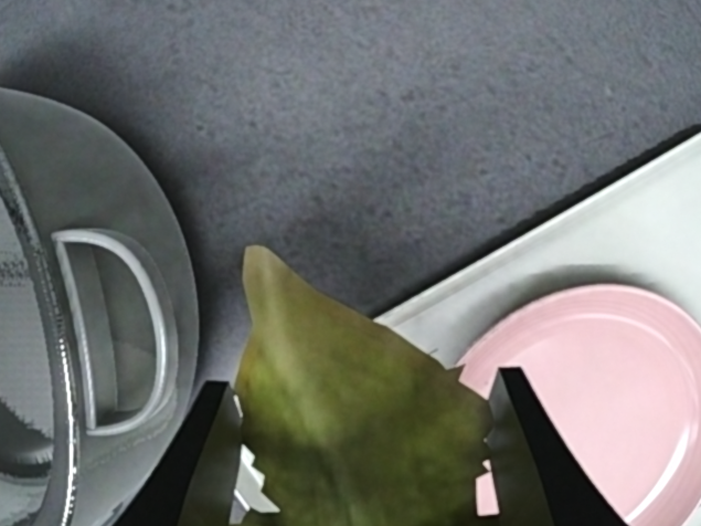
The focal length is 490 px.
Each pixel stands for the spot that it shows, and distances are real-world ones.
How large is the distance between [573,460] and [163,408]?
0.586ft

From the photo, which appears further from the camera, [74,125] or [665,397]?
[665,397]

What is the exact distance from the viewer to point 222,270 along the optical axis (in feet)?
0.884

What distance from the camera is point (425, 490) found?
0.116 metres

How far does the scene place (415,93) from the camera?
0.256m

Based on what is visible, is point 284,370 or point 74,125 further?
point 74,125

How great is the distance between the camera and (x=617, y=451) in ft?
0.833

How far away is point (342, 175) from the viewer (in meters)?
0.261

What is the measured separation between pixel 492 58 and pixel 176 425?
261 millimetres

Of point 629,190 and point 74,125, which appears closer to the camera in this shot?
point 74,125

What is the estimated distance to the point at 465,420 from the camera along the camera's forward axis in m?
0.113

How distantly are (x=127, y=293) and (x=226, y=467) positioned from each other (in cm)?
9.4

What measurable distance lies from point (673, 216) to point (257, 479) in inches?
11.61

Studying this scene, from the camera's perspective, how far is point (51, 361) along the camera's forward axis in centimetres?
14.6

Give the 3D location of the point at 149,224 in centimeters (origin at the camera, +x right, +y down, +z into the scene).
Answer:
(-8.9, -1.8, 20.6)

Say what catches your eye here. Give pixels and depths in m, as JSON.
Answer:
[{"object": "electric pot", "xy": [54, 398], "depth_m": 0.147}]

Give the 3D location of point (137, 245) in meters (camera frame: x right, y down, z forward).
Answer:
(-0.067, -0.006, 0.145)

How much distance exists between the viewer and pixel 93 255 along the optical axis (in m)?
0.156
